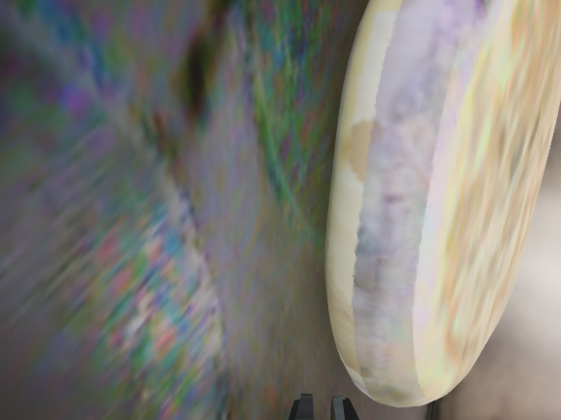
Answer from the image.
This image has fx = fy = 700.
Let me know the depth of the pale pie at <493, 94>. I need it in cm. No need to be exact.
12 cm.
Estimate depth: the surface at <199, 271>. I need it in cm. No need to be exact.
10 cm.
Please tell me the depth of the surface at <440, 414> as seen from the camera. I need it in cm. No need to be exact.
27 cm.
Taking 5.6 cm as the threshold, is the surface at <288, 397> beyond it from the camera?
Yes.
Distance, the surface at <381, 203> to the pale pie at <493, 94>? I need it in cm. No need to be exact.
3 cm.
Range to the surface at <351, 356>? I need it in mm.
130 mm.
